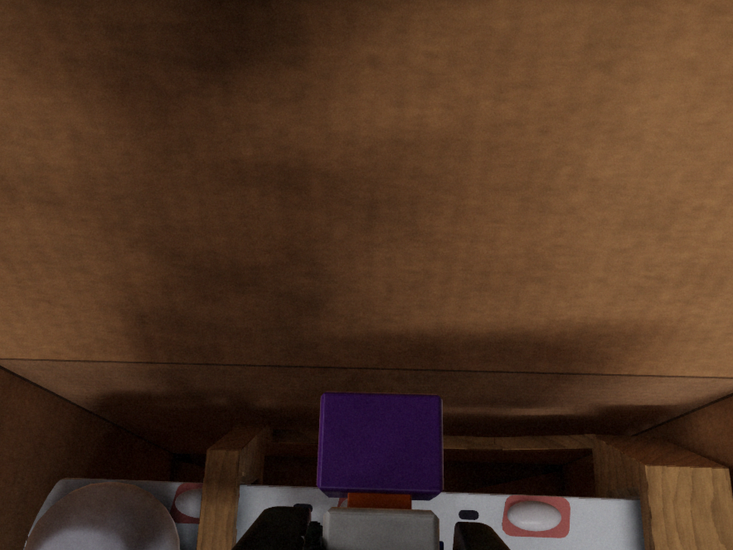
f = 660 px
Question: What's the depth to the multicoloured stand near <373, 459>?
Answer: The z-distance from the camera to the multicoloured stand near <373, 459> is 4.1 inches.

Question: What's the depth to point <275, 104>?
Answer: The z-distance from the camera to point <275, 104> is 5.4 inches.

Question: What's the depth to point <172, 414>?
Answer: The z-distance from the camera to point <172, 414> is 11.1 inches.

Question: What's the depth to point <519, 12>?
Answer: The z-distance from the camera to point <519, 12> is 4.8 inches.

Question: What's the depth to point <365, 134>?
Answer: The z-distance from the camera to point <365, 134> is 5.6 inches.

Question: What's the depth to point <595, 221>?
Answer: The z-distance from the camera to point <595, 221> is 6.2 inches.

